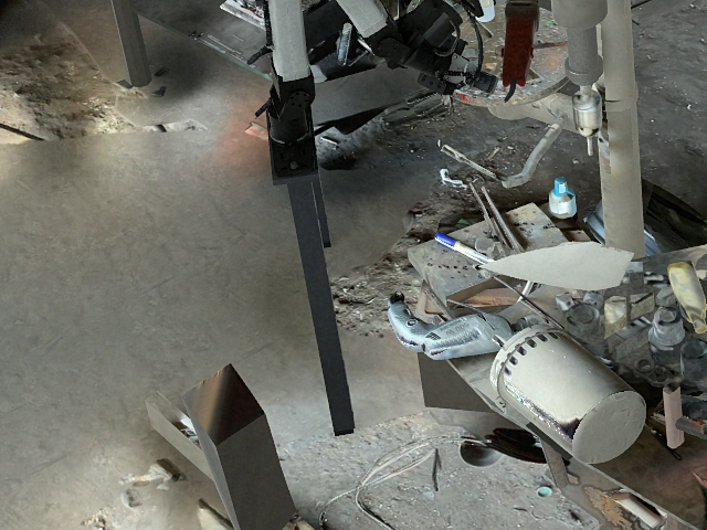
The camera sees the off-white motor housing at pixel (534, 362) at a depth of 4.22 meters.
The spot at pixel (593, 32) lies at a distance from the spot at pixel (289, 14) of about 0.53 meters.
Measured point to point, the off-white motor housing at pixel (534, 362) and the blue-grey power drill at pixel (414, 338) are 0.30 meters apart.
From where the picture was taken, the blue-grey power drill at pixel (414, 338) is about 4.44 meters away.
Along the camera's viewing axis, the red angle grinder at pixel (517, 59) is 4.44 meters out.
